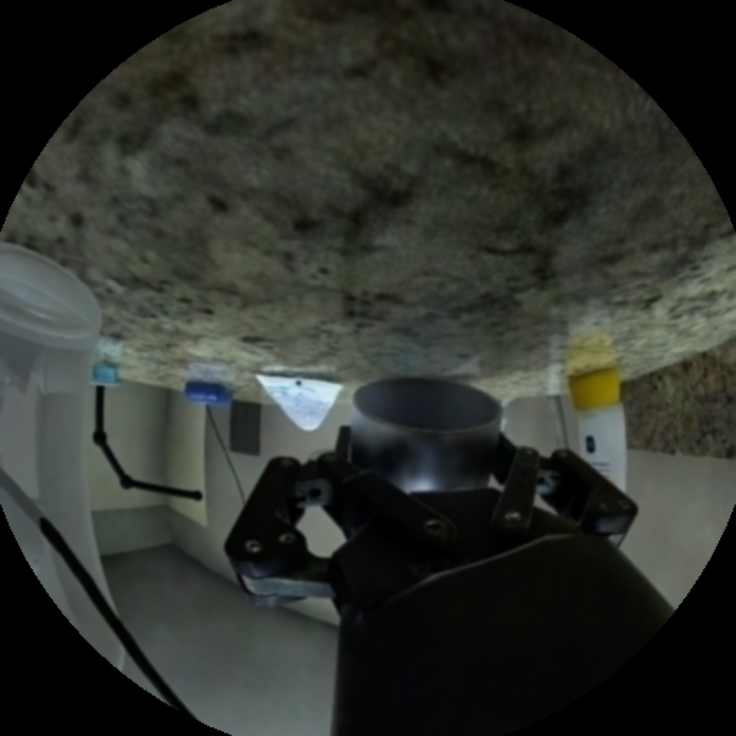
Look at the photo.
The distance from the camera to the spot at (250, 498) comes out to 7.8 cm.
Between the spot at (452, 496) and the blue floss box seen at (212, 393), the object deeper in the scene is the blue floss box seen at (212, 393).
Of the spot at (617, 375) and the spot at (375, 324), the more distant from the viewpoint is the spot at (617, 375).
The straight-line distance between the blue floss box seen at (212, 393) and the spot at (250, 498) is 17.2 cm.
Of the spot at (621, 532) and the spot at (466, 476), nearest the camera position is the spot at (621, 532).
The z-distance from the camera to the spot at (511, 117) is 1.8 cm.
